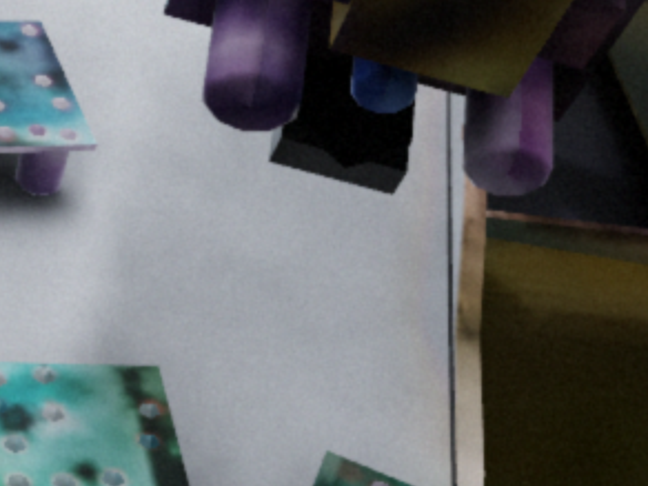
* **d(the spot at pixel (265, 34), the spot at pixel (600, 132)) (centimetres):** 125.4
* **distance from camera to the spot at pixel (291, 100) (centimetres):** 16.5
* **closest to lens, the spot at pixel (502, 132) or the spot at pixel (529, 400):** spot at pixel (502, 132)
